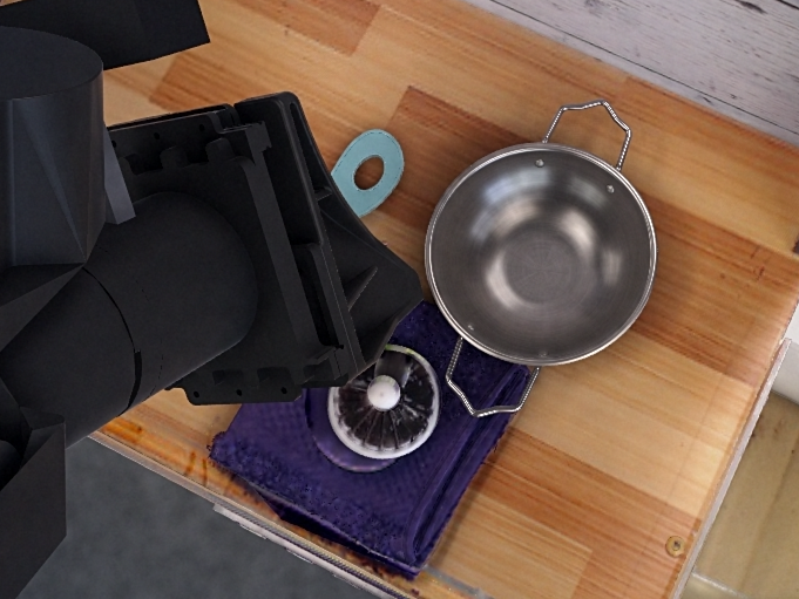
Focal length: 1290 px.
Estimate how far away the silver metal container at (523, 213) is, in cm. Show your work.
Actual span ≈ 9.8 cm
Edges: (471, 163), (604, 347)
Apparent span = √((604 − 471)² + (347 − 163)²) = 227 px
Depth = focal length × actual span ÷ apparent span = 1290 × 9.8 ÷ 227 = 55.7 cm
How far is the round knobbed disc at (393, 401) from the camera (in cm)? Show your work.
Actual span ≈ 4.7 cm
Edges: (341, 441), (434, 371)
Apparent span = √((434 − 341)² + (441 − 371)²) = 116 px
Depth = focal length × actual span ÷ apparent span = 1290 × 4.7 ÷ 116 = 52.3 cm
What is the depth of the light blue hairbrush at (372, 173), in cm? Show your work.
Actual span ≈ 3.0 cm
Edges: (346, 147), (391, 192)
Apparent span = √((391 − 346)² + (192 − 147)²) = 64 px
Depth = focal length × actual span ÷ apparent span = 1290 × 3.0 ÷ 64 = 60.5 cm
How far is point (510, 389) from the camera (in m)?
0.55
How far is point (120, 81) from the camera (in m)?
0.60
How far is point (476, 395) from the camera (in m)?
0.55
